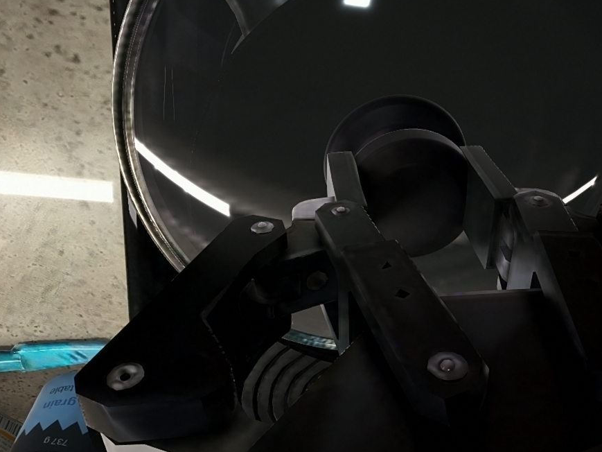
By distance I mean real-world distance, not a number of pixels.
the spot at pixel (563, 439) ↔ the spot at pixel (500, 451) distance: 9 mm.
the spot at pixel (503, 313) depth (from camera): 96 mm.
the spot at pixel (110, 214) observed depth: 401 mm.
